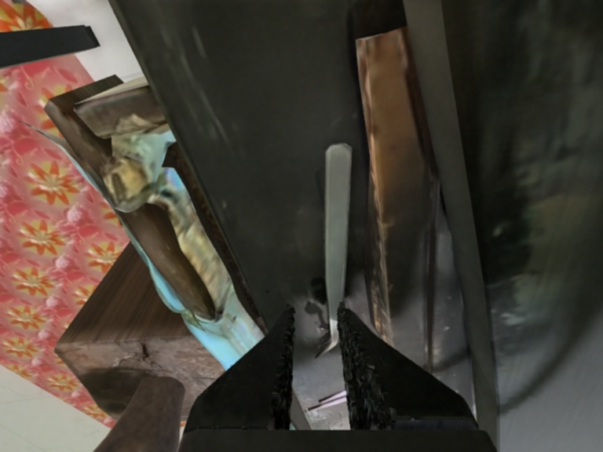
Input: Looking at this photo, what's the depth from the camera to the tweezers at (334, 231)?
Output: Roughly 134mm.
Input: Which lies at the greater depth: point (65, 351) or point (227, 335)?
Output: Point (65, 351) sits farther back.
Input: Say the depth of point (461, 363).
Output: Close to 160mm.
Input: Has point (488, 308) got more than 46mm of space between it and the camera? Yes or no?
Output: Yes
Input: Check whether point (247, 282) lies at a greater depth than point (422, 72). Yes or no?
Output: Yes
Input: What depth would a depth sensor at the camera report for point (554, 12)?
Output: Point (554, 12) sits about 54mm away.
